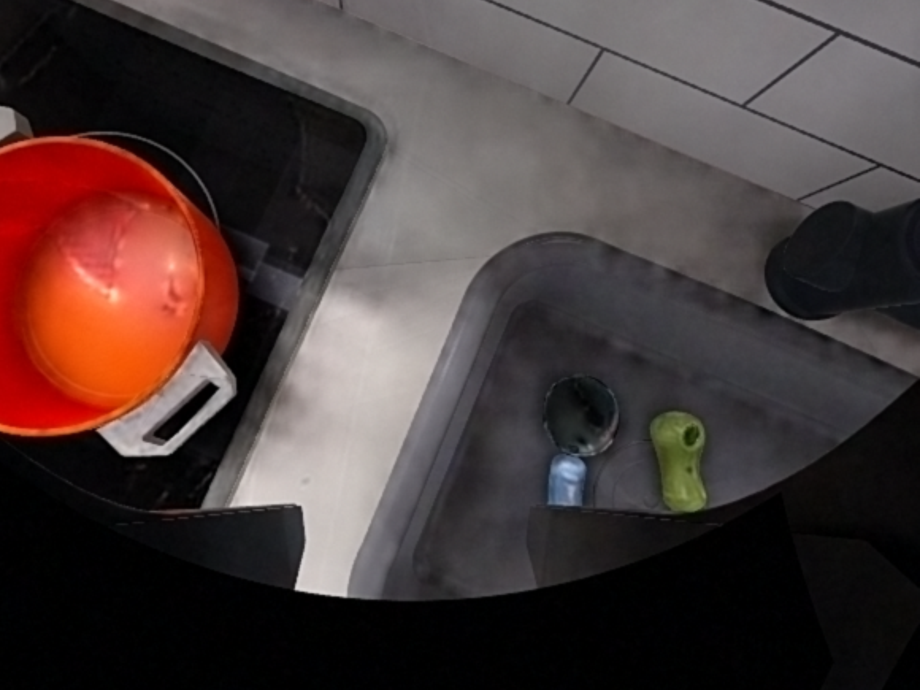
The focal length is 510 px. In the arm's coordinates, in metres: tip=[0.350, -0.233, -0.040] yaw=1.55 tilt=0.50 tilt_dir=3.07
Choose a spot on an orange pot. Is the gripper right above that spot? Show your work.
Orange pot: at (45, 229)
Where the gripper would land: (409, 472)
Offset right in the image ~ -0.127 m
Offset up in the image ~ 0.083 m
Image right, in the arm's axes = (cos(yaw), sin(yaw)) = (cos(1.55), sin(1.55)) = (0.021, 1.000)
Image up, in the arm's axes = (-sin(yaw), cos(yaw)) = (-1.000, 0.021)
Move = offset right * image right + offset up * image up = -0.127 * (0.021, 1.000) + 0.083 * (-1.000, 0.021) = (-0.086, -0.125) m
Goal = tip + move = (0.350, -0.233) + (-0.086, -0.125) = (0.264, -0.358) m
Distance to move = sqrt((-0.086)**2 + (-0.125)**2) = 0.152 m
Lined up (within 0.02 m)? 0.152 >= 0.02, so no
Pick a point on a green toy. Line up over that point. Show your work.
Green toy: at (686, 430)
Where the gripper would land: (409, 472)
Offset right in the image ~ 0.124 m
Offset up in the image ~ 0.009 m
Image right, in the arm's axes = (cos(yaw), sin(yaw)) = (cos(1.55), sin(1.55)) = (0.021, 1.000)
Image up, in the arm's axes = (-sin(yaw), cos(yaw)) = (-1.000, 0.021)
Move = offset right * image right + offset up * image up = 0.124 * (0.021, 1.000) + 0.009 * (-1.000, 0.021) = (-0.006, 0.124) m
Goal = tip + move = (0.350, -0.233) + (-0.006, 0.124) = (0.344, -0.109) m
Distance to move = sqrt((-0.006)**2 + 0.124**2) = 0.124 m
Lined up to begin with (within 0.02 m)? 0.124 >= 0.02, so no
